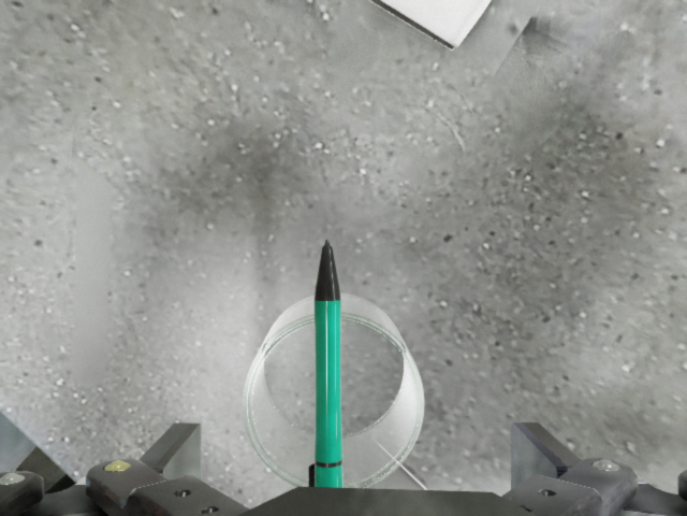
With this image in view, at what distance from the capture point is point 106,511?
0.374 feet

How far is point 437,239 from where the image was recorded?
0.346m

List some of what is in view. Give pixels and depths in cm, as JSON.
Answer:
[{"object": "green pen", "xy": [330, 288], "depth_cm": 24.5}]

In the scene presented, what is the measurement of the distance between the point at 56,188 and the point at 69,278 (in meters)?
0.050

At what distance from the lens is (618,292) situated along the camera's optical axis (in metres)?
0.348

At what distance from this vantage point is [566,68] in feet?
1.137

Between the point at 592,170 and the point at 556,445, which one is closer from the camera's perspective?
the point at 556,445

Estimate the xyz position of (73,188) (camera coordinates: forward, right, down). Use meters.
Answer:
(0.343, -0.149, -0.038)

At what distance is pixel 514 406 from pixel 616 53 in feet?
0.673

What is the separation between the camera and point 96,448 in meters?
0.345

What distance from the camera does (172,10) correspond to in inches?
13.52

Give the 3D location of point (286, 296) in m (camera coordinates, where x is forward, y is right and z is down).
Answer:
(0.345, -0.032, 0.021)

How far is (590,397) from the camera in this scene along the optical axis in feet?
1.142

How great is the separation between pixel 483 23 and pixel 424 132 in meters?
0.069

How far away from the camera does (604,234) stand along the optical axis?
348 millimetres

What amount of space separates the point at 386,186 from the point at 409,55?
74mm

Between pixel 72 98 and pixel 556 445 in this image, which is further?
pixel 72 98
